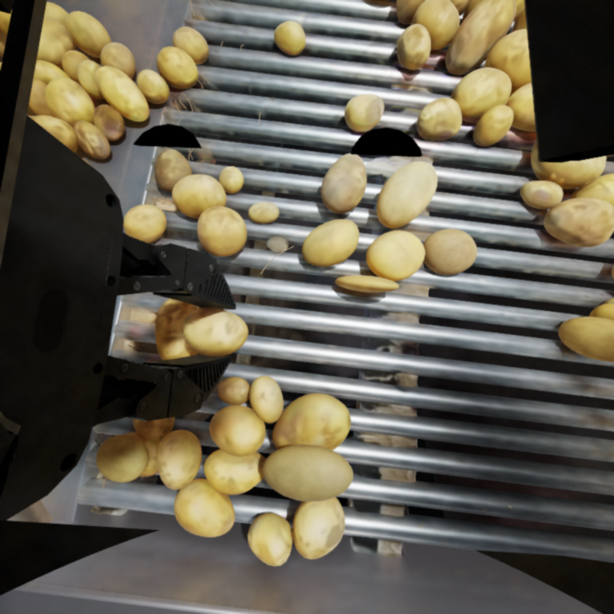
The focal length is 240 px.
<question>How far is the point at x=179, y=510 from me, looking through this camera?</question>
<answer>about 19.9 cm</answer>
<question>Guess how far the potato near x=594, y=229 is from the lens.</question>
<answer>about 23.1 cm</answer>
<question>What distance is the point at x=345, y=187 from the camera at?</question>
<answer>about 23.5 cm</answer>
<question>Say the depth of the point at x=291, y=560.</question>
<answer>about 21.3 cm</answer>
